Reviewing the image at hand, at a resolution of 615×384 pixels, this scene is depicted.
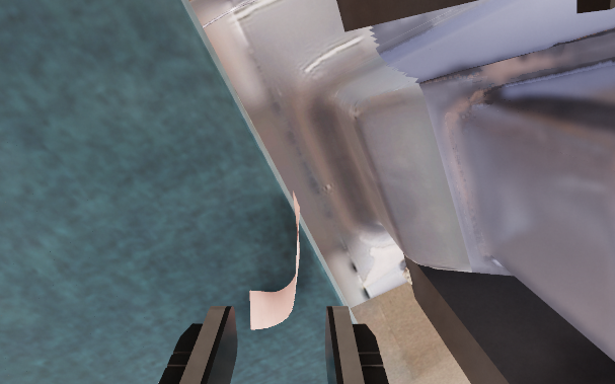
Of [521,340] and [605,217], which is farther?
[521,340]

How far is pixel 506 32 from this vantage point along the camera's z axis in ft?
1.064

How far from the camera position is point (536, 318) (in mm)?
386

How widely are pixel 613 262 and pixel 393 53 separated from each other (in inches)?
13.98

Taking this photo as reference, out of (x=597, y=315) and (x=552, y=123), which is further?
(x=597, y=315)

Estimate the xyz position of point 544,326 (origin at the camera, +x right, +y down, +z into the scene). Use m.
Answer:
(0.272, 0.154, 0.375)

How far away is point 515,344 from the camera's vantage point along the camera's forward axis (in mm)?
368

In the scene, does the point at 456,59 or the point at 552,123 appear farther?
the point at 456,59

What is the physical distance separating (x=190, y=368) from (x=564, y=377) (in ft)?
1.316

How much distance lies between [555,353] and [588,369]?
2.7 centimetres

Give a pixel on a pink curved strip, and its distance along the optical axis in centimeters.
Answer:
[261, 303], 16.2 centimeters

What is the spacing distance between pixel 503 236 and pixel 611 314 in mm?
104

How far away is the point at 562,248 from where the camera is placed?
0.238 meters

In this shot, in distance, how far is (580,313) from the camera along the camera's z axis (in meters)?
0.254

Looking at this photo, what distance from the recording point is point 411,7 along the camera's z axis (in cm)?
24.6

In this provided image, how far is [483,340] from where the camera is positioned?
38.3 centimetres

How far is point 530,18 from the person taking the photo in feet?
1.085

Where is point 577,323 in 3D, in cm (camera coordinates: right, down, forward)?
(21.7, 10.6, 26.4)
